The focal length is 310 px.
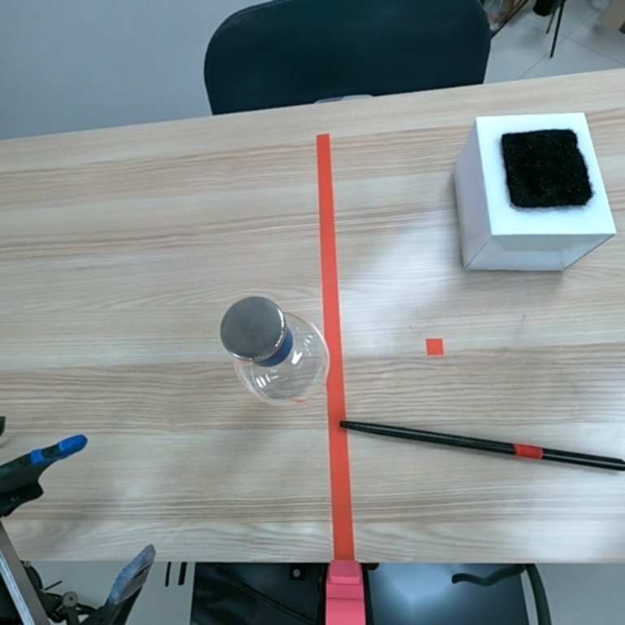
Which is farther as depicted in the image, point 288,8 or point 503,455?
point 288,8

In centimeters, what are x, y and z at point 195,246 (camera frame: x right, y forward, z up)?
(-16.1, 43.2, 9.1)

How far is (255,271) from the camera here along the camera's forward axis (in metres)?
0.411

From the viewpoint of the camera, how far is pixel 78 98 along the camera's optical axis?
0.804m

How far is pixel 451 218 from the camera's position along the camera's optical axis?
16.07 inches

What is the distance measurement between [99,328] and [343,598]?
0.400m

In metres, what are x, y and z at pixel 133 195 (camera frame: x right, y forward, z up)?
(-0.269, 0.471, 0.175)

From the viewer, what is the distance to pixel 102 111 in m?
0.857

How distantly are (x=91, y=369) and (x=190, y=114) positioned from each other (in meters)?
0.971

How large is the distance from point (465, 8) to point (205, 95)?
85.1 centimetres

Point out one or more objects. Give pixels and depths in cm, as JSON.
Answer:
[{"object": "black rod", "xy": [438, 439], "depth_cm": 31.9}, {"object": "white box", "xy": [509, 237], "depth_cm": 31.5}]

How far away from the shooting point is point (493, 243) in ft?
1.076

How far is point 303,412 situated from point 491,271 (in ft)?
0.916

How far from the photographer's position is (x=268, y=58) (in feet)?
1.636

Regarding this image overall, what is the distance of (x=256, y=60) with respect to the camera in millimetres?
497

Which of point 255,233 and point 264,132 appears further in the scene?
point 264,132

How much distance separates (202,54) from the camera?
930 mm

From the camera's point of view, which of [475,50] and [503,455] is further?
[475,50]
